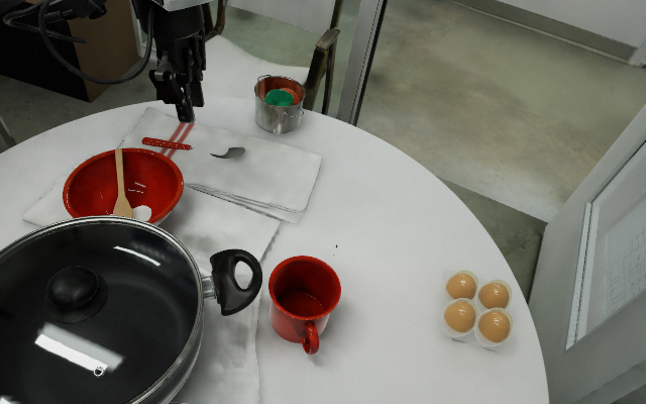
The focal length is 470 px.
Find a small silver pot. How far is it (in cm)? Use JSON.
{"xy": [279, 114], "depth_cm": 84.3}
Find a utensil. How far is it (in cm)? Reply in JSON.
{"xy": [144, 140], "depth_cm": 80.2}
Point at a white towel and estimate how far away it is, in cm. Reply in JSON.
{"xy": [264, 170], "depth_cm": 80.5}
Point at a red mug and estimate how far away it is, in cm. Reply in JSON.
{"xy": [295, 296], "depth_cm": 65.7}
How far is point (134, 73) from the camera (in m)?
0.482
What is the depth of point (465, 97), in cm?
234.7
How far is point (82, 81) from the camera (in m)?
1.830
